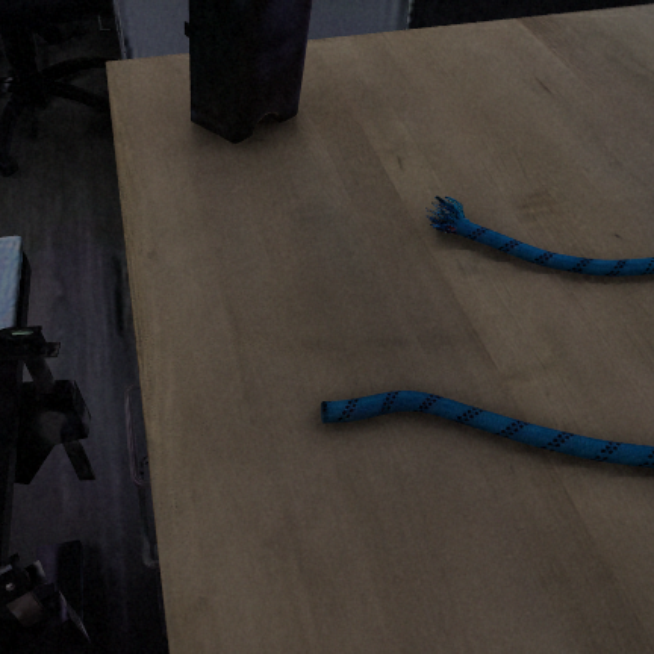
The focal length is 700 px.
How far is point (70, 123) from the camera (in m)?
2.301
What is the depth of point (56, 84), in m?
2.182
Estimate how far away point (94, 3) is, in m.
1.913
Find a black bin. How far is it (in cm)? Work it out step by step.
Pixel: (252, 70)
Opposite edges: (189, 71), (302, 71)
Apparent span = 302 - 189 = 113 px
True span ≈ 10.4 cm
Depth = focal length × true span / apparent span = 700 × 10.4 / 113 = 64.4 cm
